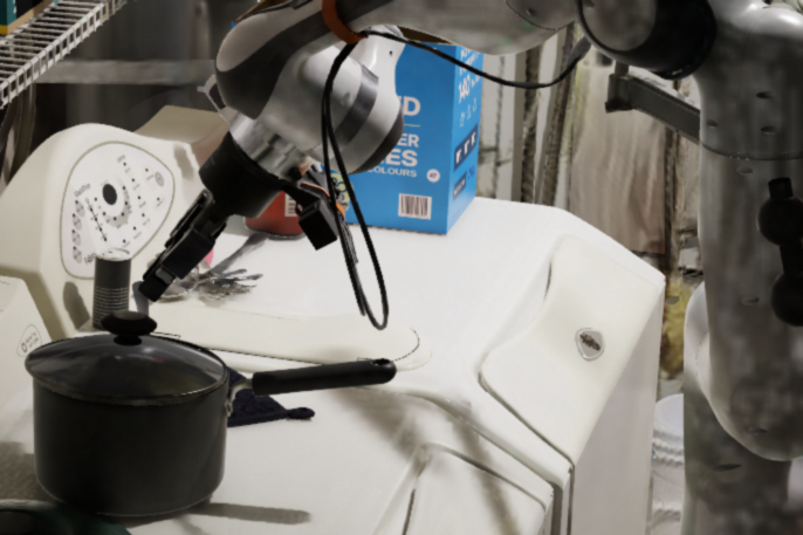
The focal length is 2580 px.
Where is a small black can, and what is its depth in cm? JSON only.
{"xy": [105, 278], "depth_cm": 285.8}
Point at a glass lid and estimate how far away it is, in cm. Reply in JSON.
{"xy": [177, 372], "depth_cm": 241.5}
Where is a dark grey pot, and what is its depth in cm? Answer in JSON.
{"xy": [185, 454], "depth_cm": 241.9}
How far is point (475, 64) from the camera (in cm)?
327.1
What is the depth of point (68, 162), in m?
2.98
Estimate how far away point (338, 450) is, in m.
2.60
